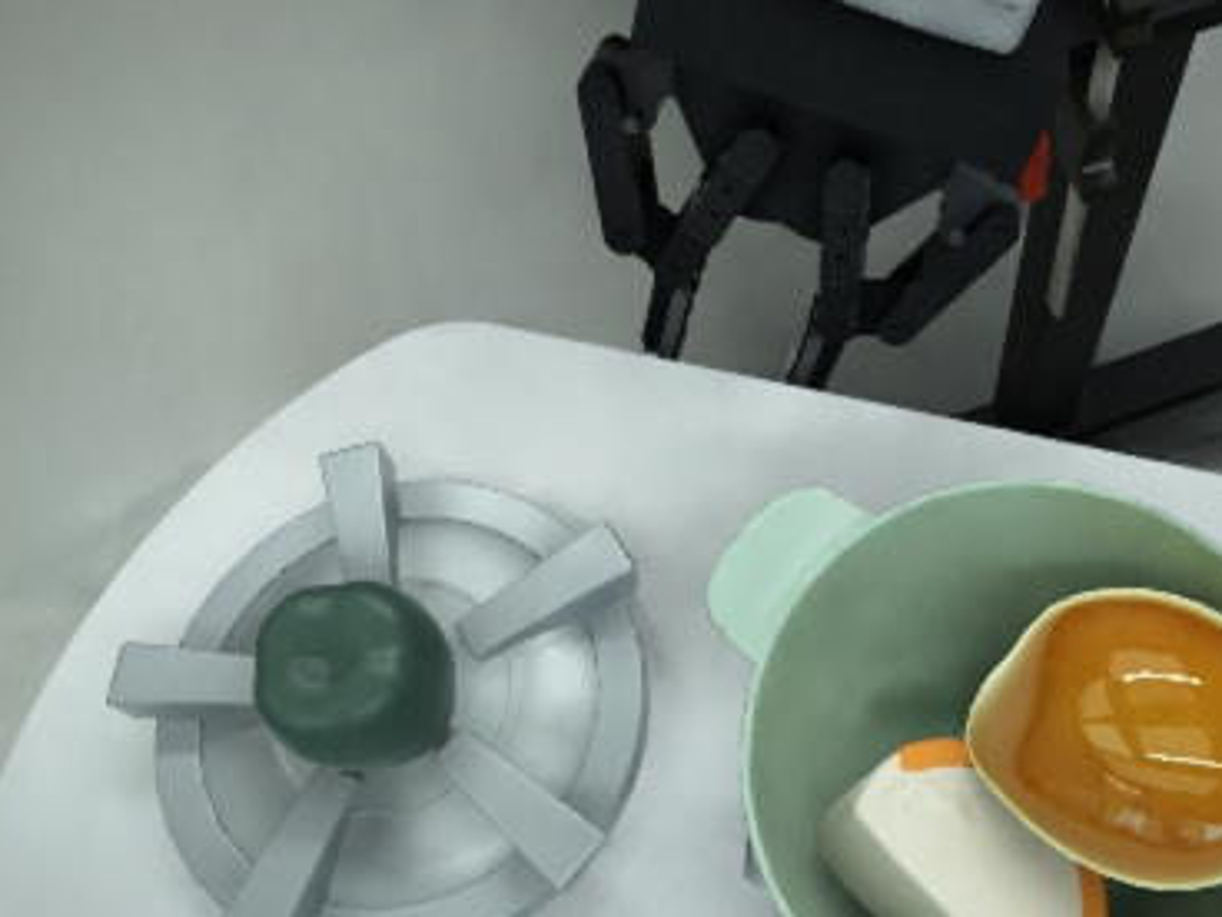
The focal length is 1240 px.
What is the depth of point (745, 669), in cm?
33.9
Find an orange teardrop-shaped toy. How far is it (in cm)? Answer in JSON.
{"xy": [1200, 706], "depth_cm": 23.2}
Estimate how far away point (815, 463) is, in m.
0.364
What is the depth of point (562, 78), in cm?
162.3
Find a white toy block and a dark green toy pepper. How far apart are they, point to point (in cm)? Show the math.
White toy block: pixel (928, 815), depth ≈ 25.7 cm
Dark green toy pepper: pixel (376, 676), depth ≈ 28.1 cm
Difference in the image plane ≈ 12.4 cm
Depth difference = 28.1 - 25.7 = 2.4 cm
Distance = √(difference in the image plane² + depth difference²) = √(12.4² + 2.4²) = 12.6 cm
